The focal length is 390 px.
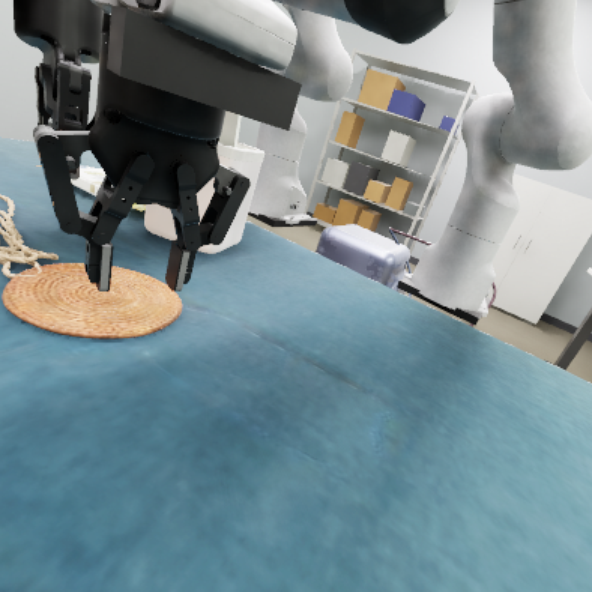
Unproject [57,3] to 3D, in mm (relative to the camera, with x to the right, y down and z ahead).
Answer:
(-211, -265, 391)

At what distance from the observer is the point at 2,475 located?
0.740 feet

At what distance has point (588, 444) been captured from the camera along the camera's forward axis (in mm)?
427

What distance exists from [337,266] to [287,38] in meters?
0.605

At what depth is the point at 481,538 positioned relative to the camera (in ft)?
0.869

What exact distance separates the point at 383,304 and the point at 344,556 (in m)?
0.479

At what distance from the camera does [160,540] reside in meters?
0.212

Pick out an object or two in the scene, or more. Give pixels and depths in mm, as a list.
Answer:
- orange brown woven round coaster [96, 314]: 387 mm

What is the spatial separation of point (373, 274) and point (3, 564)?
0.842 meters

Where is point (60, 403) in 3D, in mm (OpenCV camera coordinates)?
(-159, 78, 283)

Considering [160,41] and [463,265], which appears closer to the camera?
[160,41]

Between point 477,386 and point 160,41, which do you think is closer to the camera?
point 160,41

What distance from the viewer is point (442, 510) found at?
280mm

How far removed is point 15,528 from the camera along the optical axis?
20.2 centimetres

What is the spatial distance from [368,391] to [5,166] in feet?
2.476

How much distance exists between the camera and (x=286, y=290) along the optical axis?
0.593 metres

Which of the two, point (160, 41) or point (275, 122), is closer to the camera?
point (160, 41)

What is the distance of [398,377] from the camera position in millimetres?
446
